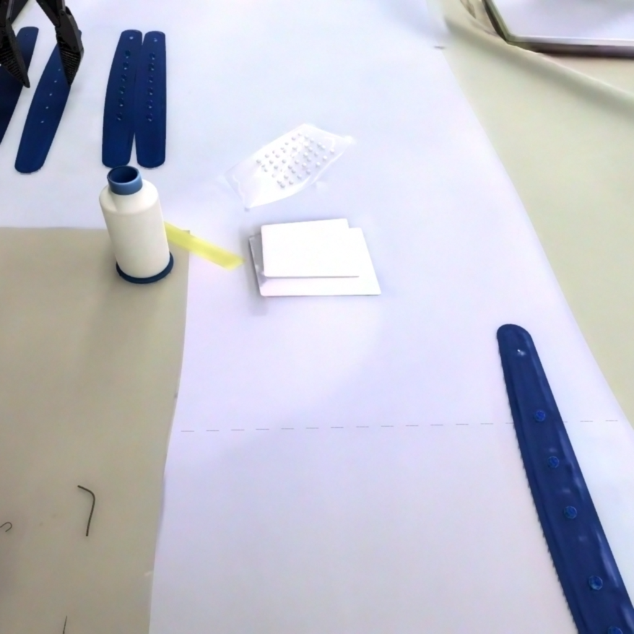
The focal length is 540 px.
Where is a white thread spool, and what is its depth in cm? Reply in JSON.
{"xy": [135, 199], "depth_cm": 47.8}
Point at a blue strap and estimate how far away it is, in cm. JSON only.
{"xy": [44, 119], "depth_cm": 71.8}
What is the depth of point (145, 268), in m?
0.531
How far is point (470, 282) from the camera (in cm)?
58.3
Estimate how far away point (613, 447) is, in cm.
46.5
